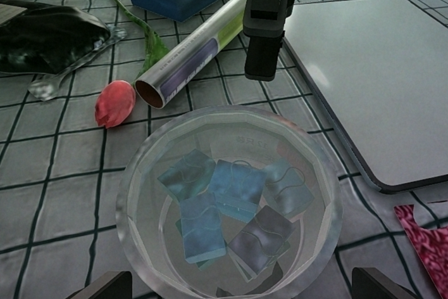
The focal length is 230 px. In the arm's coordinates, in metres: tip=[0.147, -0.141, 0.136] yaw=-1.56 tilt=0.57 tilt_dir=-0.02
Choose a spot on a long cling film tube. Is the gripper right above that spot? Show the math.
Long cling film tube: at (200, 54)
Where the gripper would land: (238, 291)
Gap right in the image ≈ -0.037 m
Gap up in the image ≈ 0.200 m
Image right, in the arm's axes = (cos(yaw), sin(yaw)) = (cos(-1.56), sin(-1.56)) = (0.011, -1.000)
Image up, in the arm's axes = (-sin(yaw), cos(yaw)) = (1.000, 0.011)
Move = gap right · image right + gap up · image up = -0.037 · (0.011, -1.000) + 0.200 · (1.000, 0.011) = (0.200, 0.039) m
Goal = tip + move = (0.147, -0.141) + (0.200, 0.039) = (0.347, -0.102) m
Distance to move = √(0.200² + 0.039²) = 0.204 m
Lined up (within 0.02 m)? 0.204 ≥ 0.02, so no
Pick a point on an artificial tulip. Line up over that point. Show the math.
Artificial tulip: at (108, 114)
Where the gripper would land: (238, 291)
Gap right in the image ≈ -0.104 m
Gap up in the image ≈ 0.120 m
Image right, in the arm's axes = (cos(yaw), sin(yaw)) = (cos(-1.56), sin(-1.56)) = (0.011, -1.000)
Image up, in the arm's axes = (-sin(yaw), cos(yaw)) = (1.000, 0.011)
Move = gap right · image right + gap up · image up = -0.104 · (0.011, -1.000) + 0.120 · (1.000, 0.011) = (0.119, 0.105) m
Goal = tip + move = (0.147, -0.141) + (0.119, 0.105) = (0.266, -0.036) m
Distance to move = √(0.119² + 0.105²) = 0.159 m
Lined up already (within 0.02 m)? 0.159 ≥ 0.02, so no
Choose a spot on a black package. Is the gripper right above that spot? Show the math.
Black package: at (65, 45)
Where the gripper would land: (238, 291)
Gap right in the image ≈ -0.181 m
Gap up in the image ≈ 0.222 m
Image right, in the arm's axes = (cos(yaw), sin(yaw)) = (cos(-1.56), sin(-1.56)) = (0.011, -1.000)
Image up, in the arm's axes = (-sin(yaw), cos(yaw)) = (1.000, 0.011)
Move = gap right · image right + gap up · image up = -0.181 · (0.011, -1.000) + 0.222 · (1.000, 0.011) = (0.220, 0.183) m
Goal = tip + move = (0.147, -0.141) + (0.220, 0.183) = (0.367, 0.042) m
Distance to move = √(0.220² + 0.183²) = 0.286 m
Lined up (within 0.02 m)? 0.286 ≥ 0.02, so no
